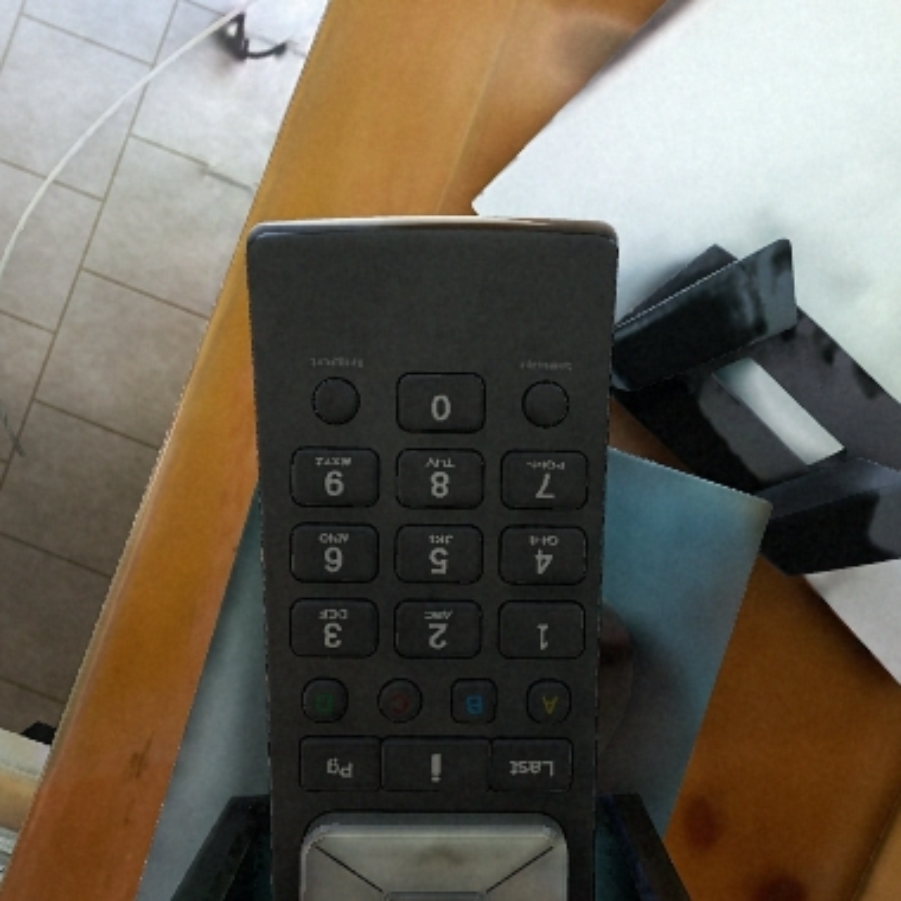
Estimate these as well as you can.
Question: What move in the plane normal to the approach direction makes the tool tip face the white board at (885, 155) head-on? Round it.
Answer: right 19 centimeters, then up 18 centimeters

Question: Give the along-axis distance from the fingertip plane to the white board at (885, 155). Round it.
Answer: roughly 14 centimeters

